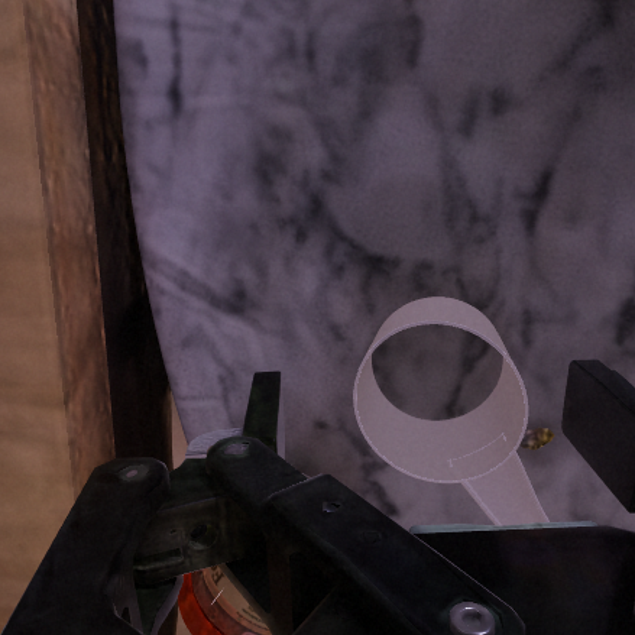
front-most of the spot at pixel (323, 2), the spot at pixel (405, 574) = spot at pixel (405, 574)
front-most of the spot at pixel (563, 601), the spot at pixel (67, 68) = spot at pixel (563, 601)
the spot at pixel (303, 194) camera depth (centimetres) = 21
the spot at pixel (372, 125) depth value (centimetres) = 20
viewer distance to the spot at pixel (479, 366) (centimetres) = 21
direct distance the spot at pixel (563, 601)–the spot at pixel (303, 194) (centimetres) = 15
